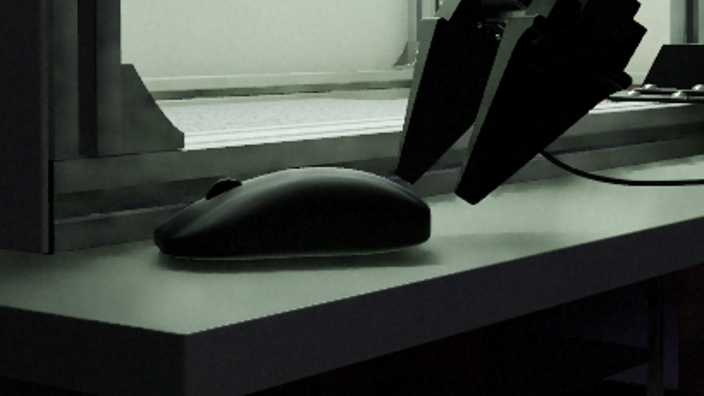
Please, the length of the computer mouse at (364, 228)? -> Approximately 108 mm.
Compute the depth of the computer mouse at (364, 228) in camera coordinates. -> Approximately 632 mm.
